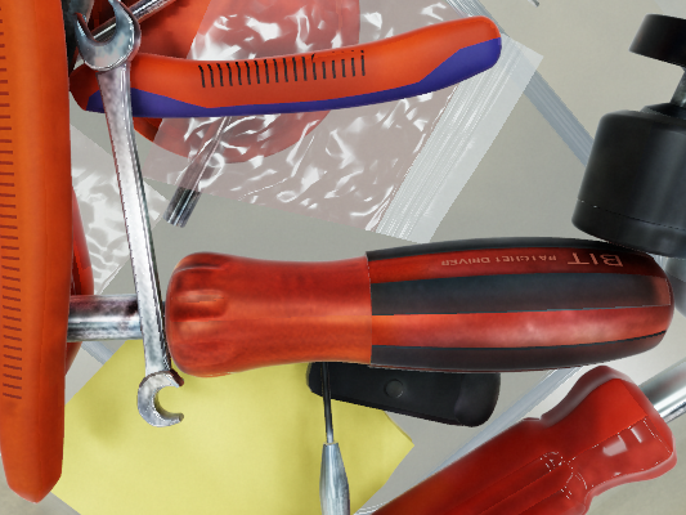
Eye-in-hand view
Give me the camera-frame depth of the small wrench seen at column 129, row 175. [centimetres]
12.0 centimetres
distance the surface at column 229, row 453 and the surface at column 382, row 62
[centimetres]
10.6 centimetres
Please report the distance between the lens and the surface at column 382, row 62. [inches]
4.4 inches
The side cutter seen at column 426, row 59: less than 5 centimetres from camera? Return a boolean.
false
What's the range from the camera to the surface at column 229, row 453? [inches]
6.2 inches
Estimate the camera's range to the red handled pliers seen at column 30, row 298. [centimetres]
11.3 centimetres
